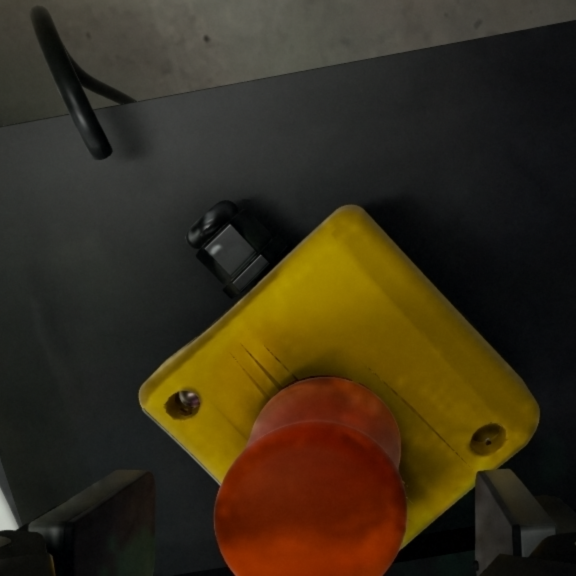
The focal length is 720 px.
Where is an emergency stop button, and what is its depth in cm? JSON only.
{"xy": [383, 442], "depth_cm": 14.8}
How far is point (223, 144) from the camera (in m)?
0.220
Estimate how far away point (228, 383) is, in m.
0.175
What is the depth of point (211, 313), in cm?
23.3
